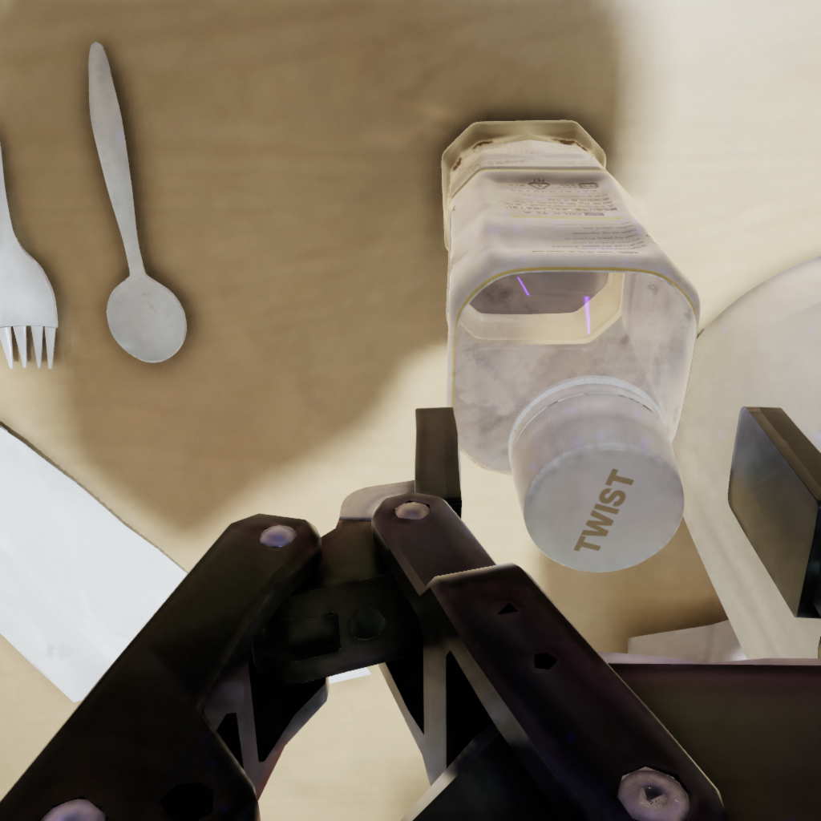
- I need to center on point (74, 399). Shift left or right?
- left
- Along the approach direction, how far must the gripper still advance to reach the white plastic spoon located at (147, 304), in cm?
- roughly 20.4 centimeters
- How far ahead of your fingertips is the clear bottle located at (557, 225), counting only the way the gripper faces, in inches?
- roughly 2.5 inches
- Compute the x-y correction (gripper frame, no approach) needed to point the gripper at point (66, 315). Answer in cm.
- 19.4 centimeters left / 4.1 centimeters down
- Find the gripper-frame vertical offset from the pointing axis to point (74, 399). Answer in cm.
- 8.3 centimeters down
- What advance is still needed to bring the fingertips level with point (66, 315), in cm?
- roughly 20.9 centimeters
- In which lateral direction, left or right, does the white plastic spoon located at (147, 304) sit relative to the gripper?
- left
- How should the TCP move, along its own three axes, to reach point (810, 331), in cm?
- 10.6 centimeters right / 2.5 centimeters down / 14.8 centimeters forward
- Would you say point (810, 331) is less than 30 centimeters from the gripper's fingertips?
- yes
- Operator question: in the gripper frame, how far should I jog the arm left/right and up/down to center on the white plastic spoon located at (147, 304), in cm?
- 15.5 centimeters left / 3.4 centimeters down
